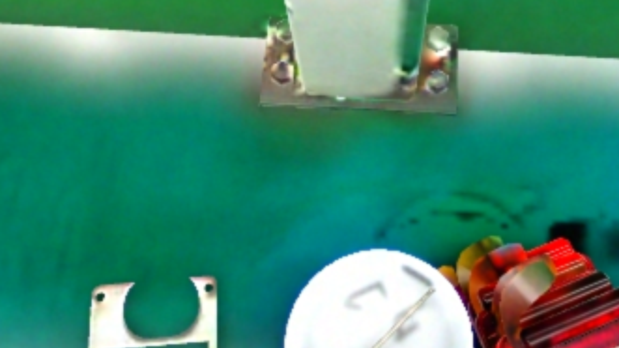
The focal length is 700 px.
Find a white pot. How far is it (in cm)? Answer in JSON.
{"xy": [345, 319], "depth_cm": 25.0}
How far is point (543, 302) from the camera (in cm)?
24.9
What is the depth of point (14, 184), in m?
0.301
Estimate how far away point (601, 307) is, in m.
0.239
